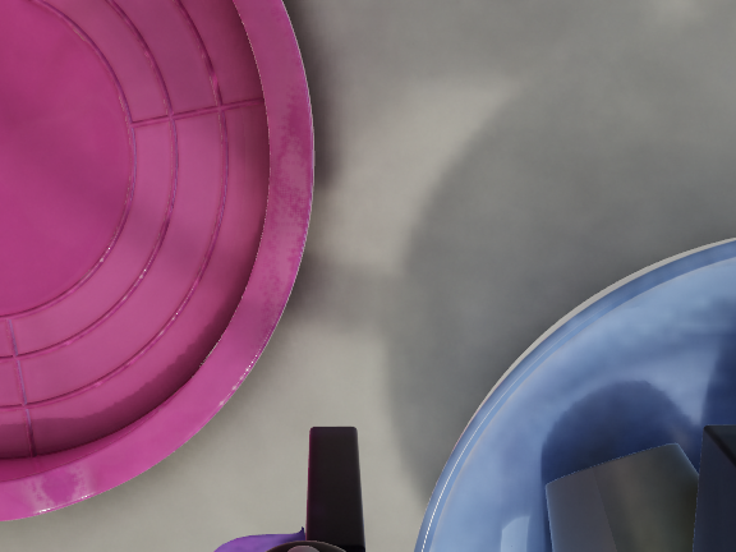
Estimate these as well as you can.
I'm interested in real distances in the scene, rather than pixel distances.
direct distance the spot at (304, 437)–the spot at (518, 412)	6.3cm
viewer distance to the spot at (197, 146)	25.7cm
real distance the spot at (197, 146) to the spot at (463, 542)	11.1cm
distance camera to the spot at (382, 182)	25.6cm
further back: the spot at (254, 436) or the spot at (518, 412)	the spot at (254, 436)
